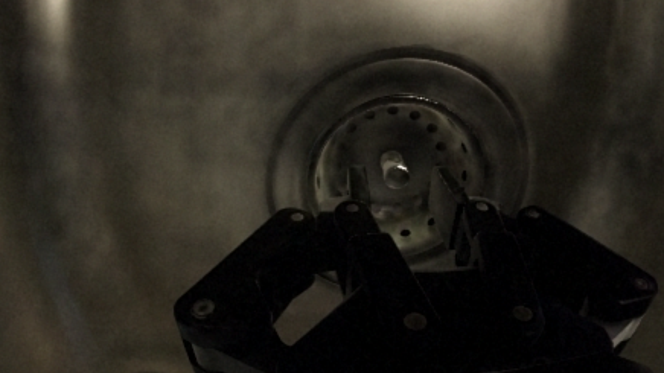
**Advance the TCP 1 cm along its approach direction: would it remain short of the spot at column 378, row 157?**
yes

